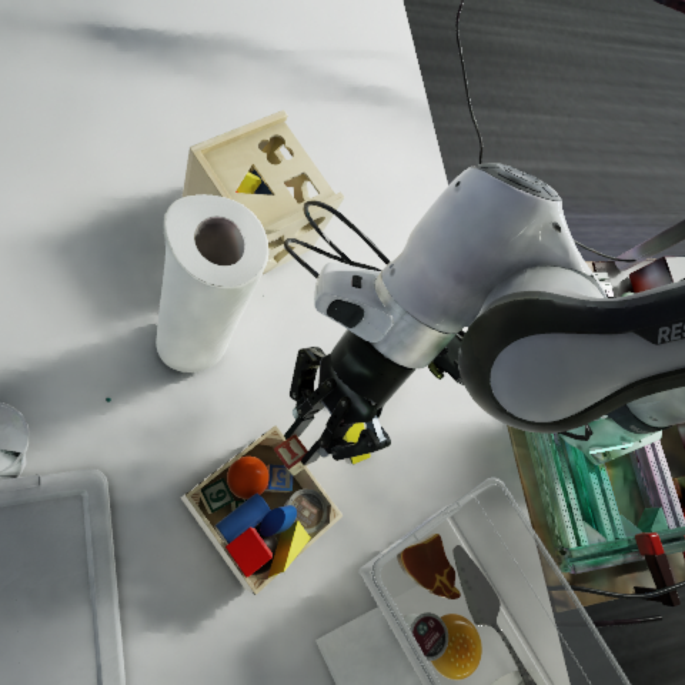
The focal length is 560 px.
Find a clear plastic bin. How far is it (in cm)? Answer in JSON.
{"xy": [491, 511], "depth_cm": 68.9}
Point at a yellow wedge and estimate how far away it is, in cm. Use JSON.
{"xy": [294, 537], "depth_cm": 62.7}
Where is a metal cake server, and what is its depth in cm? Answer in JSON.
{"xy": [490, 607], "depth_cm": 72.1}
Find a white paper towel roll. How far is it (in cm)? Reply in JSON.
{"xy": [226, 267], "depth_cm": 47.2}
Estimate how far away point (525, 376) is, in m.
0.357
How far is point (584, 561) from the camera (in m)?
0.888
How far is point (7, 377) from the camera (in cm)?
66.4
